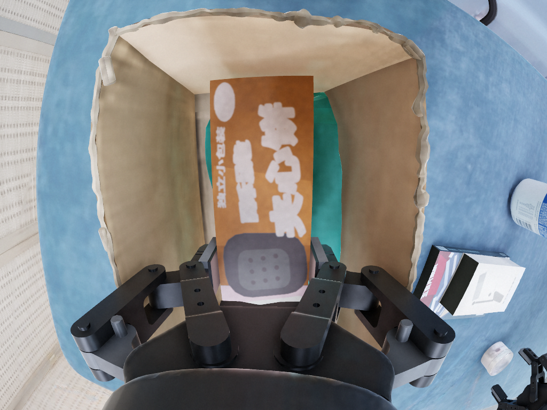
Distance from point <454, 83> to point <237, 121> in cm?

24.7 cm

Figure out whether point <232, 285> or point <306, 126> is nearer the camera.

point <306, 126>

What's the z-distance of point <485, 151> from the camera in cm?

23.5 cm

How far back from the lens is point <454, 83> in cm?

21.7 cm

Please report the distance between the lens and point <237, 121>. (in cm)

12.5 cm

